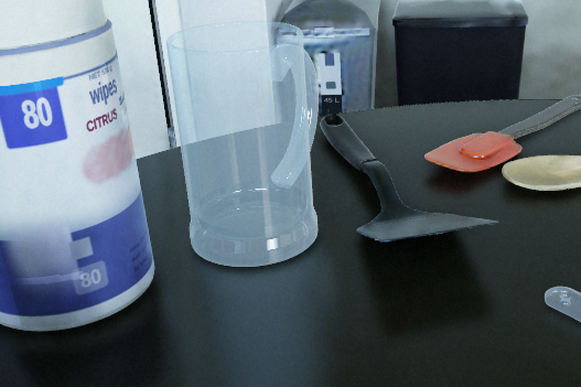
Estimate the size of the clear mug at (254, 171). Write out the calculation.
Physical span: about 17.5 cm
Edge pixels: (236, 20), (266, 264)
Span in the image = sqrt((266 - 236)^2 + (264 - 20)^2) = 246 px
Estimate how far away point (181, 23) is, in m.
1.878
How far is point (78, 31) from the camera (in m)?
0.401
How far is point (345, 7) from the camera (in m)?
1.932
